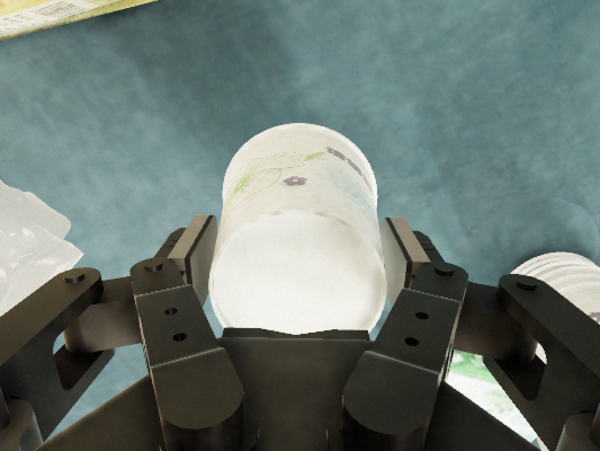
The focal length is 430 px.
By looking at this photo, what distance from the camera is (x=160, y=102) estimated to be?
0.797 feet

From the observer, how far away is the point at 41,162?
10.13 inches

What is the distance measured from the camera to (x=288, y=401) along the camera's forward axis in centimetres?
7.2

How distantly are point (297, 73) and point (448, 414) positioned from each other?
0.204m

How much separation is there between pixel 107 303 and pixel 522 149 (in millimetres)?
240

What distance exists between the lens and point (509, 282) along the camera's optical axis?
10.7 cm

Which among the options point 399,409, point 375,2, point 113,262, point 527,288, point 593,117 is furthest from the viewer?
point 113,262

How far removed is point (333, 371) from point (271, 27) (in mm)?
201

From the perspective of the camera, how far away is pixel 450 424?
0.224 feet

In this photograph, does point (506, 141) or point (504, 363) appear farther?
point (506, 141)

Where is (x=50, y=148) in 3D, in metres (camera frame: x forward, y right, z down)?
(0.254, -0.151, -0.047)

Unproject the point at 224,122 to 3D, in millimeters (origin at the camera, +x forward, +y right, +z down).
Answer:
(247, -44, -60)

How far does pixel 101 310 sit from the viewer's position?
0.347 feet

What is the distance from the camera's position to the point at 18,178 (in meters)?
0.261

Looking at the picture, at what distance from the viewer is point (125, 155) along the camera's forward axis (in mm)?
255

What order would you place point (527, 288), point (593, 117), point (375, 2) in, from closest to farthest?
point (527, 288) → point (375, 2) → point (593, 117)

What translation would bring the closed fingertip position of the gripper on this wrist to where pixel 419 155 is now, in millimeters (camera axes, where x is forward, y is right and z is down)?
(99, 71, -48)

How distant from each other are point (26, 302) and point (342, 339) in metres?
0.072

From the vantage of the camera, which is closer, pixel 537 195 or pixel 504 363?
pixel 504 363

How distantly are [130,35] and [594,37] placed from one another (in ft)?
0.815

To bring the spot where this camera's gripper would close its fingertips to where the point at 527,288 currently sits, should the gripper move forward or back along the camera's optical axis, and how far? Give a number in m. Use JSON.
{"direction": "back", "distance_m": 0.052}

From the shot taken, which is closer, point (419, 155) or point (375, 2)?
point (375, 2)

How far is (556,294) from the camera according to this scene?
10.2 centimetres

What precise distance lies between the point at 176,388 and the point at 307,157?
10.6 cm

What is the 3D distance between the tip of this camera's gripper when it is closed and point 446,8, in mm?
157

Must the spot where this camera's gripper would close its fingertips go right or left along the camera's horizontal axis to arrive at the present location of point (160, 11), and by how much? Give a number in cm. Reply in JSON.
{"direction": "left", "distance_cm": 7.4}

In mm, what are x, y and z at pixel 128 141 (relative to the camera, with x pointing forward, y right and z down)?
(252, -102, -50)
